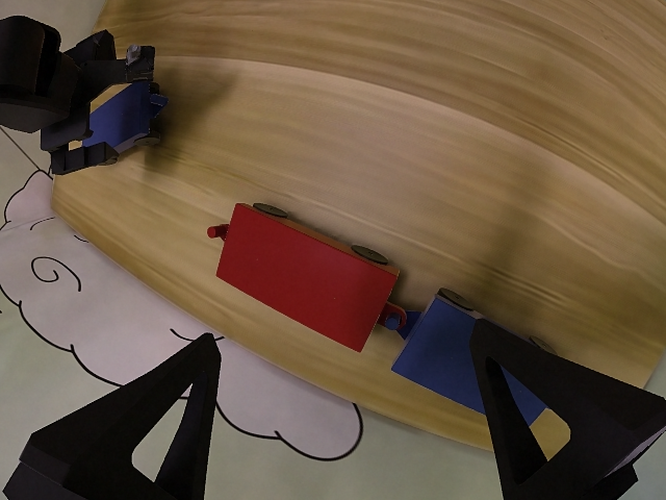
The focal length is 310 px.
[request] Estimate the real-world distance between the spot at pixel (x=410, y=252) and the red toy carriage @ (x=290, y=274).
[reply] Roughly 0.105m in a straight line.
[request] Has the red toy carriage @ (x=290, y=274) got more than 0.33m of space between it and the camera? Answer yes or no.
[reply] No.
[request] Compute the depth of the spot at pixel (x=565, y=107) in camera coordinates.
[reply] 0.201m, roughly.
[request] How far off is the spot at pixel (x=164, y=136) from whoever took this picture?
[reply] 0.323m from the camera.
